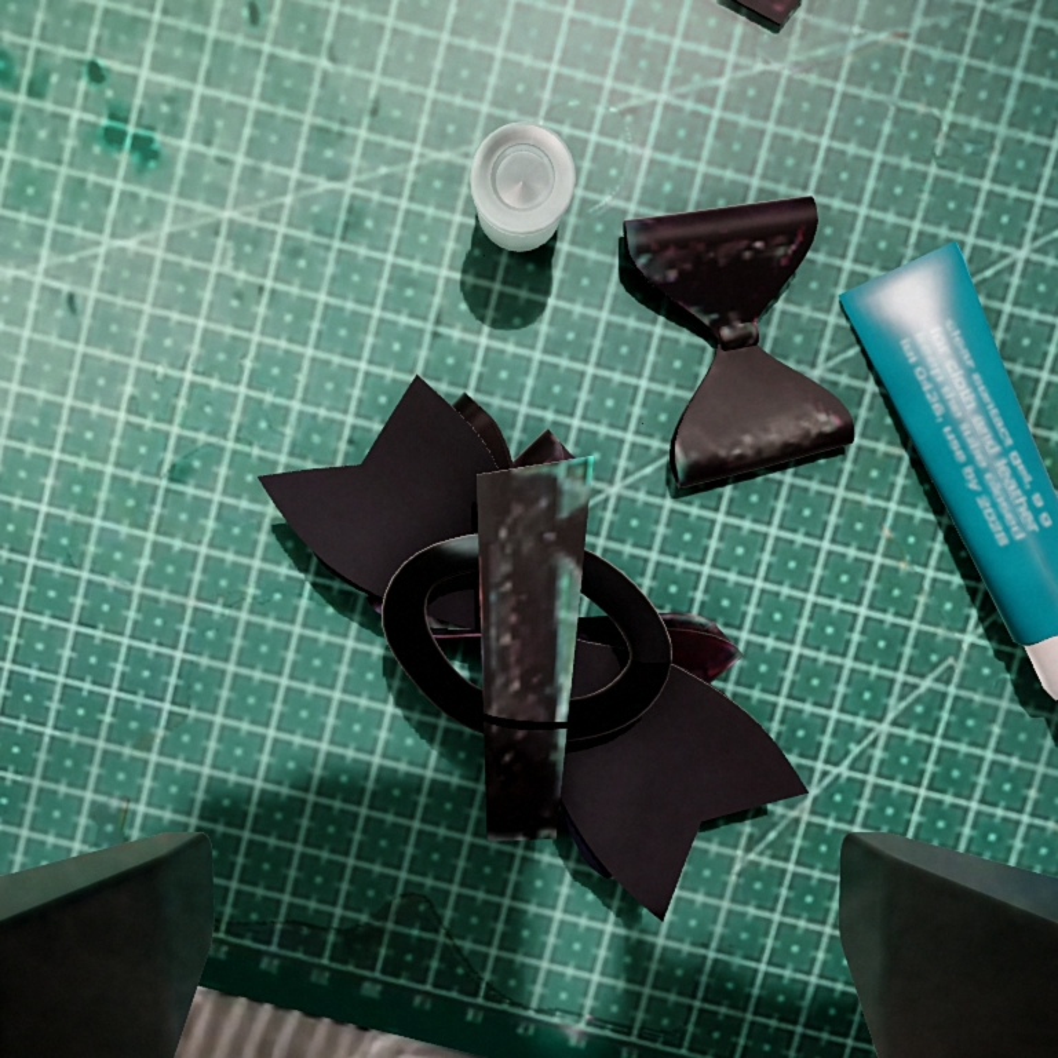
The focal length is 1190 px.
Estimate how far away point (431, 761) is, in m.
0.223
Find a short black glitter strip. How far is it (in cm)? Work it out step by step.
Location: (526, 634)
Opposite edges: (535, 465), (535, 721)
Size in the image = 721 - 465 = 256 px
Actual size ≈ 4.1 cm
Distance from the camera = focal length · actual size / size in the image = 1190 · 4.1 / 256 = 19.1 cm
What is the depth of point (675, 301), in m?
0.210
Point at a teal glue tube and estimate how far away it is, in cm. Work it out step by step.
Location: (991, 464)
Opposite edges: (928, 474), (1028, 427)
Size in the image = √((1028 - 928)² + (474 - 427)²) = 110 px
Actual size ≈ 1.9 cm
Distance from the camera = focal length · actual size / size in the image = 1190 · 1.9 / 110 = 20.6 cm
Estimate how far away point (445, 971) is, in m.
0.227
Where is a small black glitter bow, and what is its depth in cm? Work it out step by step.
Location: (750, 434)
Opposite edges: (717, 208), (761, 468)
Size in the image = √((761 - 717)² + (468 - 208)²) = 264 px
Actual size ≈ 4.6 cm
Distance from the camera = focal length · actual size / size in the image = 1190 · 4.6 / 264 = 20.7 cm
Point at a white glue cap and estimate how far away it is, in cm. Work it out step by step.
Location: (537, 185)
Opposite edges: (472, 161), (567, 208)
Size in the image = √((567 - 472)² + (208 - 161)²) = 106 px
Actual size ≈ 1.6 cm
Distance from the camera = focal length · actual size / size in the image = 1190 · 1.6 / 106 = 18.0 cm
